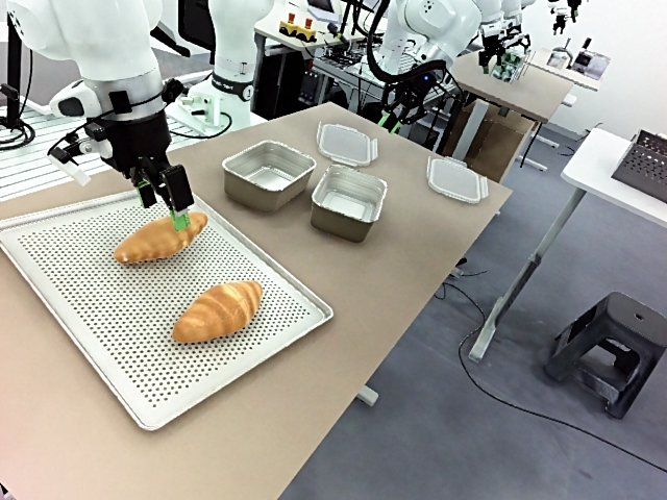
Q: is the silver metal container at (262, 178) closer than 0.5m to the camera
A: no
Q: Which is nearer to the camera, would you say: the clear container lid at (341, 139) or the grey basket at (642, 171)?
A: the clear container lid
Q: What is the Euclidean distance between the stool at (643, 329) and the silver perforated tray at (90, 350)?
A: about 2.00m
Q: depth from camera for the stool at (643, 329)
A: about 1.85m
